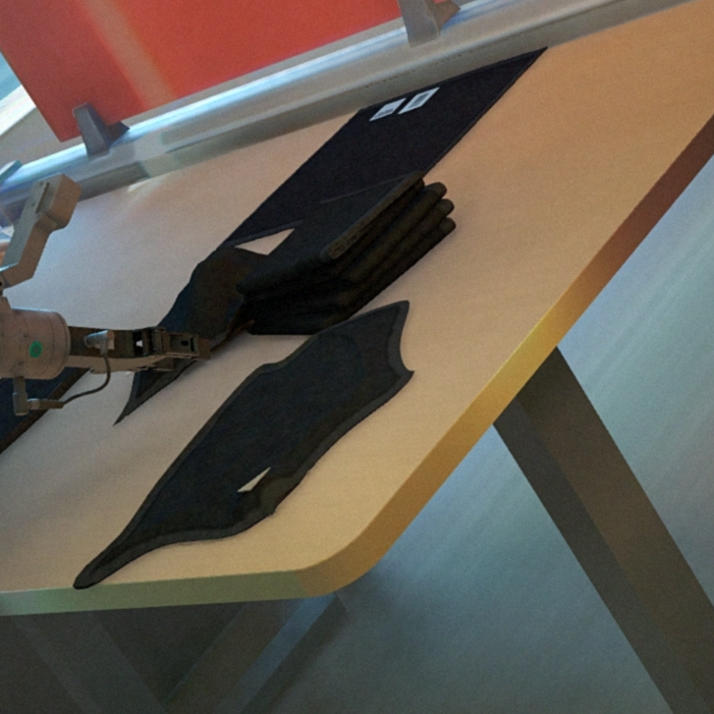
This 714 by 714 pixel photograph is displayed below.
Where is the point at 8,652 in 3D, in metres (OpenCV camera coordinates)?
(-0.520, 0.441, 2.916)

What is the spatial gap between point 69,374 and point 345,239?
0.464 meters

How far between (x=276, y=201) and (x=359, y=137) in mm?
131

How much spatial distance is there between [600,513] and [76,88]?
4.075 feet

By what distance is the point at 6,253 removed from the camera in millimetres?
1600

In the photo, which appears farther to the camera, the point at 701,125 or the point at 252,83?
the point at 252,83

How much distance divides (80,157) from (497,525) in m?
0.836

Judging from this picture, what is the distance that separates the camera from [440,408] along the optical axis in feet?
4.883

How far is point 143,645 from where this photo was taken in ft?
10.117

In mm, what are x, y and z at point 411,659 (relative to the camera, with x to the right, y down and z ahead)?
(78, 429, 2774)

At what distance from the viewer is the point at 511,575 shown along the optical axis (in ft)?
9.267

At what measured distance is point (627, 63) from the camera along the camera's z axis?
197.3cm

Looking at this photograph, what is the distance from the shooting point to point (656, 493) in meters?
2.795

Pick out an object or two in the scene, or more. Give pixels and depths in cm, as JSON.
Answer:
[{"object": "folded black cloth", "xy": [359, 214], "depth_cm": 180.4}, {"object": "black towel", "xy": [227, 466], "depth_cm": 159.9}]

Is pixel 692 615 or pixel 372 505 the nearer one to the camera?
pixel 372 505

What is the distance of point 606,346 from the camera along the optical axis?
331.8 centimetres

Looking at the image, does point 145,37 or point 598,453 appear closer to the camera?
point 598,453

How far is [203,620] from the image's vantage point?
317.0 cm
